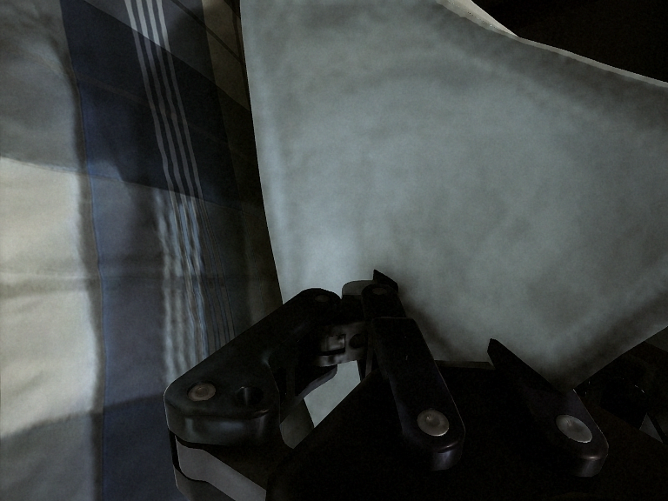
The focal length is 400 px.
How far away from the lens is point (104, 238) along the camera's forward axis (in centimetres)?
27.1

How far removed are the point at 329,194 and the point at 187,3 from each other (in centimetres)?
40.5

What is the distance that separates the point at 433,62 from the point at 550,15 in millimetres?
1105

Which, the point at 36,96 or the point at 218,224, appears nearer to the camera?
the point at 36,96

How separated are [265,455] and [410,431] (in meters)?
0.030

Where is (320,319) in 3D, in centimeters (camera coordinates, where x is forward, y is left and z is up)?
(11.3, 0.4, -2.0)

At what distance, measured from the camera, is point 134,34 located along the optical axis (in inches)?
13.96

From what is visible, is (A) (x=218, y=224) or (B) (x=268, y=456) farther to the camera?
(A) (x=218, y=224)

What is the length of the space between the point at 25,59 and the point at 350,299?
0.288m

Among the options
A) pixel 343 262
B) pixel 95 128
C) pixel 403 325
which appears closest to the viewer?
pixel 403 325

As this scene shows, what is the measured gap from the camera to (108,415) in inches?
9.55

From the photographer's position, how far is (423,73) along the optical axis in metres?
0.104

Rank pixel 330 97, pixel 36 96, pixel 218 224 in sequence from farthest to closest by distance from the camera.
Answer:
pixel 218 224 > pixel 36 96 > pixel 330 97

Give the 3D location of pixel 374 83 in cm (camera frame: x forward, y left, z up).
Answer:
(12.0, -1.2, 5.1)

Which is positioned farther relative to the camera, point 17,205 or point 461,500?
point 17,205

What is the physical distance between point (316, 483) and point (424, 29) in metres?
0.106

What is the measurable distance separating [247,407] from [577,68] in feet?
0.287

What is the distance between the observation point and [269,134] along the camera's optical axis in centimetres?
19.5

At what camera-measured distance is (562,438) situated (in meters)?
0.069

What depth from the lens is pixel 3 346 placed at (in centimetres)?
21.0

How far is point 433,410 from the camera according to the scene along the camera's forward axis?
0.073 meters

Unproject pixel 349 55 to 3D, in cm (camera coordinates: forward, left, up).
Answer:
(13.0, -0.5, 6.4)

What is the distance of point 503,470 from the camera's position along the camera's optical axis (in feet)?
0.230
